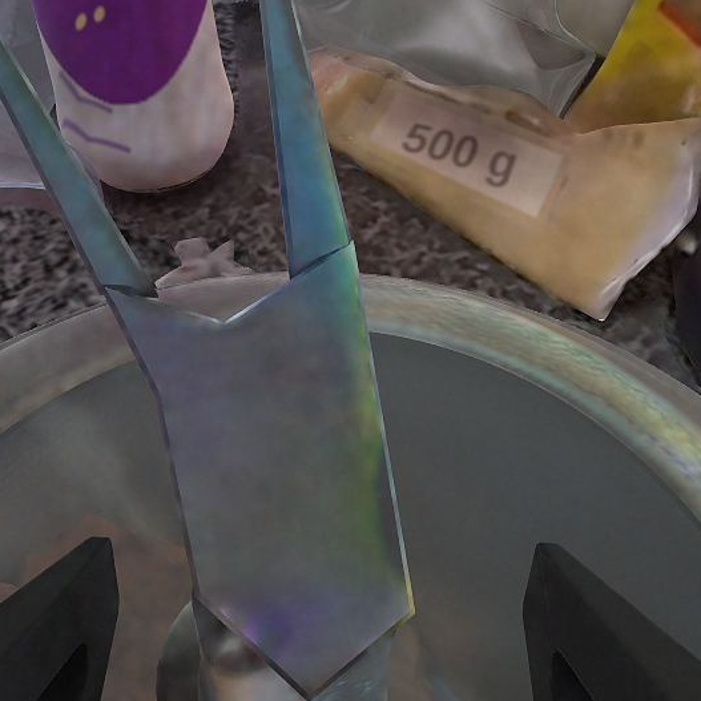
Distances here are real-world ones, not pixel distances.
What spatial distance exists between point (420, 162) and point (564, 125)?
81 mm

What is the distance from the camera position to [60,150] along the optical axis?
9.7 cm

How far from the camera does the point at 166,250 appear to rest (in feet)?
1.376

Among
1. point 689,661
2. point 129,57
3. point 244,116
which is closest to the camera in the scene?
point 689,661

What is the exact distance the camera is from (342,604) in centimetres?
8.3

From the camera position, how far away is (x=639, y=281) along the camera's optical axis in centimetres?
42.1

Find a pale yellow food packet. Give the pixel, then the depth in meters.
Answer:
[420, 135], 0.456 meters

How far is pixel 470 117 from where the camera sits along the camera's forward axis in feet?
1.451

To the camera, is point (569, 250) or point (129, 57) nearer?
point (129, 57)

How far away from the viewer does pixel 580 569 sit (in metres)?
0.098

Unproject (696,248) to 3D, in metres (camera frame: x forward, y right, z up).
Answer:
(0.374, 0.164, 0.048)

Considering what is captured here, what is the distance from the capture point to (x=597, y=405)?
0.528ft

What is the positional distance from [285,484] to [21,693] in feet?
0.117

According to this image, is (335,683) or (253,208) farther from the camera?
(253,208)

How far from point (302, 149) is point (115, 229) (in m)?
0.027

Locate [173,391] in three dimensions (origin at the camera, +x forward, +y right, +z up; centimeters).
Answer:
(8.9, -2.0, -0.5)

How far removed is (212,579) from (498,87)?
406 mm

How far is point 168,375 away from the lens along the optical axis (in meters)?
0.089
